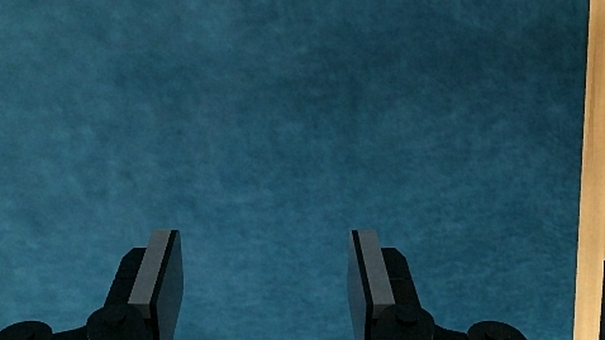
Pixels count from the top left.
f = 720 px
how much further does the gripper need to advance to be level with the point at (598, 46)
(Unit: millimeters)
153 mm
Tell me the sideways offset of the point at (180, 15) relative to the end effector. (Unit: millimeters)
40 mm left
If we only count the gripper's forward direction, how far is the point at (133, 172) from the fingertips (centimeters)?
14.9 cm
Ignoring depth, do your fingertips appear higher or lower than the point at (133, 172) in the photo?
lower
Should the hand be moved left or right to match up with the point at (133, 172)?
left
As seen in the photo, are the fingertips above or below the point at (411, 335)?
above
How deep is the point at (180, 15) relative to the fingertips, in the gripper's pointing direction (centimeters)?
15.1 cm
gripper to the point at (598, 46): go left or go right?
right
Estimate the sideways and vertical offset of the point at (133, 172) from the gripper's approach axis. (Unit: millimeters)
67 mm left / 42 mm down
